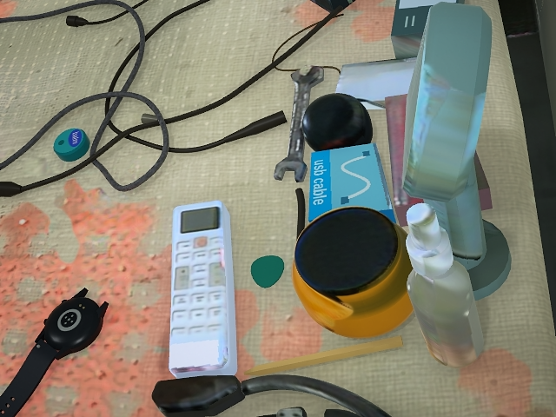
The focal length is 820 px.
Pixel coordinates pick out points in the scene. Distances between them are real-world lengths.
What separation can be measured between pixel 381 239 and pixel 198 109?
0.27 m

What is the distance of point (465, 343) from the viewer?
0.49 meters

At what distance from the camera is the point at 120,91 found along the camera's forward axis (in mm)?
754

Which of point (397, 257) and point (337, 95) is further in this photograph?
point (337, 95)

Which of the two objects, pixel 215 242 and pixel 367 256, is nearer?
pixel 367 256

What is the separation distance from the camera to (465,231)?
510 millimetres

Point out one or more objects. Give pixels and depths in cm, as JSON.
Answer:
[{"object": "white remote control", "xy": [208, 228], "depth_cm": 62.1}, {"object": "yellow speaker", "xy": [364, 267], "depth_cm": 51.1}, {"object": "long grey braided cable", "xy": [109, 176], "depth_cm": 70.3}, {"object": "clear spray bottle", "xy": [440, 318], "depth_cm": 46.6}, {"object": "long black cable", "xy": [272, 122], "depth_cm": 68.2}, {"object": "pale green mini fan", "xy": [427, 166], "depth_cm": 40.6}]

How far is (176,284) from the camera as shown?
1.957ft

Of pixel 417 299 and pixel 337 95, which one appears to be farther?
pixel 337 95

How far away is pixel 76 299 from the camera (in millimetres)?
626

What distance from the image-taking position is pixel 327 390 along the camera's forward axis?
0.51 metres

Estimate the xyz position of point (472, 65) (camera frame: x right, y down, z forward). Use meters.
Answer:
(0.092, -0.068, 0.390)

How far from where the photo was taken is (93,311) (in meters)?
0.61

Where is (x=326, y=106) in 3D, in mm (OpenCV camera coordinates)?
(38, -80, 646)

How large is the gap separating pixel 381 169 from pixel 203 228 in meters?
0.14

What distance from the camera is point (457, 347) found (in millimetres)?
493

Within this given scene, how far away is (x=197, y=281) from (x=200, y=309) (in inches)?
0.97

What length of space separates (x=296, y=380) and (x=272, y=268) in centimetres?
10.4
